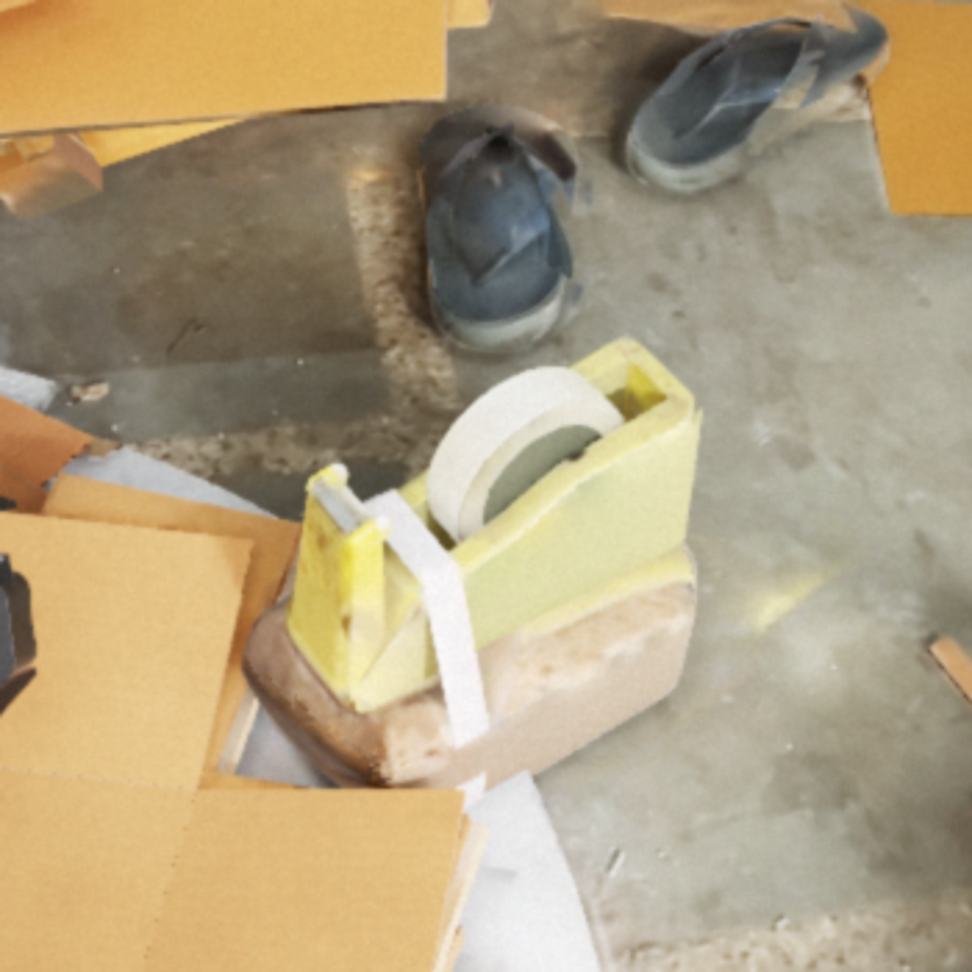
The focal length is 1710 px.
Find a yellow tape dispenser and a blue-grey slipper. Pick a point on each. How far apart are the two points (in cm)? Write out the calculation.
Yellow tape dispenser: at (523, 562), depth ≈ 94.7 cm
Blue-grey slipper: at (670, 151), depth ≈ 141.9 cm
Gap in the image plane ≈ 33.5 cm
Depth gap = 141.9 - 94.7 = 47.2 cm
Total distance = √(gap in the image plane² + depth gap²) = √(33.5² + 47.2²) = 57.9 cm
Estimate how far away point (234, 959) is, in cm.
88.0
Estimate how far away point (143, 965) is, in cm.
88.6
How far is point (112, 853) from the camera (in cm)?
92.5
